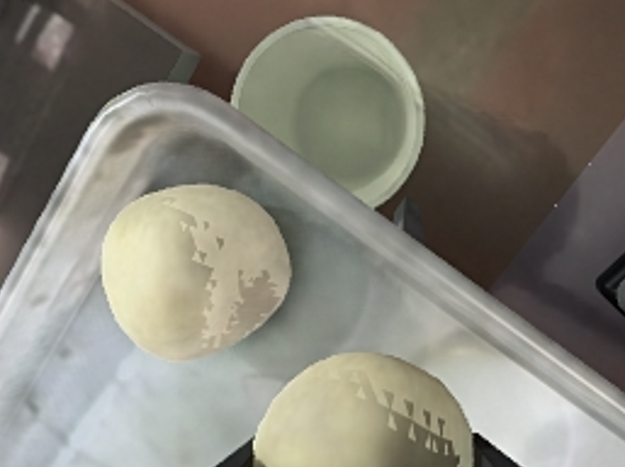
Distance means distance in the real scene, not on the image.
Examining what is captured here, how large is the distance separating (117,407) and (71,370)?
0.024 m

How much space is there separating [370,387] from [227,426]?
123 millimetres

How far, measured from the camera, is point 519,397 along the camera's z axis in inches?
8.48

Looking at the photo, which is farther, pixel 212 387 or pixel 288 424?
pixel 212 387

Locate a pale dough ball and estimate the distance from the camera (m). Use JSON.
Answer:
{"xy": [159, 251], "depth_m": 0.175}

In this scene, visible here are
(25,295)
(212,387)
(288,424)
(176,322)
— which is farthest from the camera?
(212,387)

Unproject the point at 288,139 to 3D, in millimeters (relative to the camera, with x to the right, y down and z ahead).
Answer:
(-41, -174, 1148)

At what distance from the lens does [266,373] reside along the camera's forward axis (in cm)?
23.1

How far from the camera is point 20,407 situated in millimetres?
252

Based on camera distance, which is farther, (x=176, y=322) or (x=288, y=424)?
(x=176, y=322)

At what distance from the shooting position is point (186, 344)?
0.190 meters

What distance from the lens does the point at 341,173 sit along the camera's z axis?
3.921 feet

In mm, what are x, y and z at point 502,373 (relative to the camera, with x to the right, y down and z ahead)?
(74, 55, 215)

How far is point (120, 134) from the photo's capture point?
0.196 meters

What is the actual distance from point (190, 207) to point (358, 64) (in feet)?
3.353

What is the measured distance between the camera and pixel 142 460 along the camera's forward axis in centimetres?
24.9

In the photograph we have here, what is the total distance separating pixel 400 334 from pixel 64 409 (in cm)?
14.5

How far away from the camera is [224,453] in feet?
0.793
